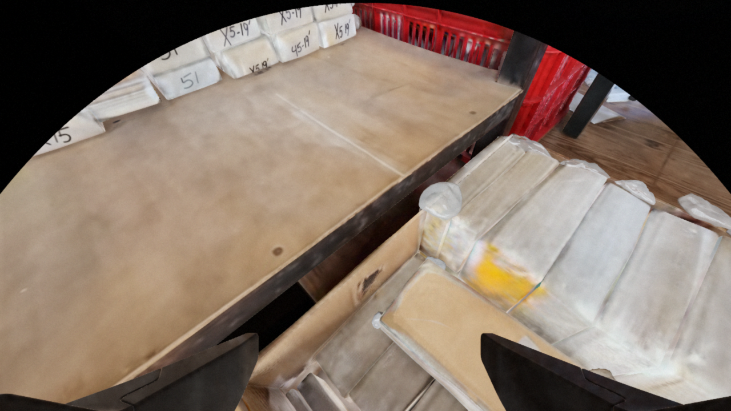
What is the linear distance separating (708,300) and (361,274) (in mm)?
294

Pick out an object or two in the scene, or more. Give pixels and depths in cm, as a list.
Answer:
- packet [554, 203]: 29.5 cm

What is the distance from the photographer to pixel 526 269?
25.0 centimetres

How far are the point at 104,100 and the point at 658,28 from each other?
51.0 centimetres

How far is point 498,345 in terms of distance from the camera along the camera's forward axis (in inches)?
3.52

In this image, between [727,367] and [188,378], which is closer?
[188,378]

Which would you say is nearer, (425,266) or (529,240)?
(529,240)

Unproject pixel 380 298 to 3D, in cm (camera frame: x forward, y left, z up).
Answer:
(32.4, -1.8, -11.2)

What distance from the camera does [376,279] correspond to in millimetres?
307

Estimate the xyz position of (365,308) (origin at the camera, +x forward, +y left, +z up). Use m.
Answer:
(0.317, 0.000, -0.122)

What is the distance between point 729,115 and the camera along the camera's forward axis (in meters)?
0.012

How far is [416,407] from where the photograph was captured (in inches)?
9.97

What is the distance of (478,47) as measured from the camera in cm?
47.8

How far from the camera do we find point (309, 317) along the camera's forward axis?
0.231 metres

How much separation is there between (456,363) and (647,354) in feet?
0.465

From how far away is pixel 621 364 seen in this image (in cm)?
22.1

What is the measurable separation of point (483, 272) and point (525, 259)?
1.84 inches

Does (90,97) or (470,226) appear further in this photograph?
(470,226)
